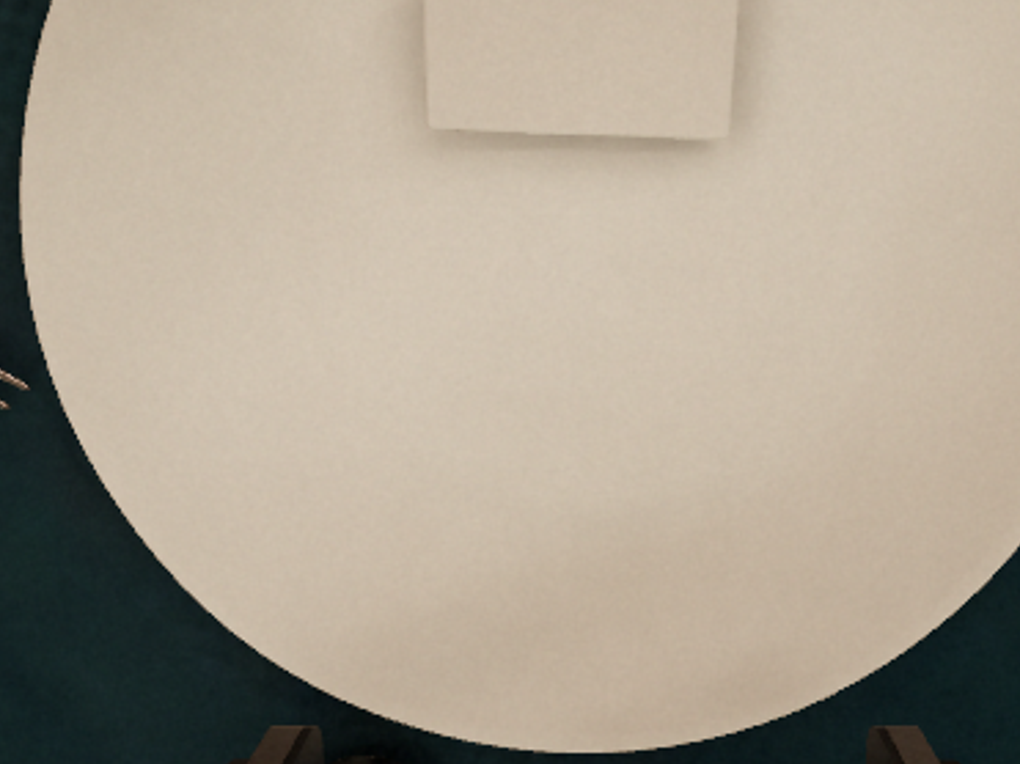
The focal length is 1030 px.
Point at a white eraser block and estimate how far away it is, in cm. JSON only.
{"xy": [603, 39], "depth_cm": 18.4}
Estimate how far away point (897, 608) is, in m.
0.214
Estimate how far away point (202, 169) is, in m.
0.198
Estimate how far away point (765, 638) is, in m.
0.220
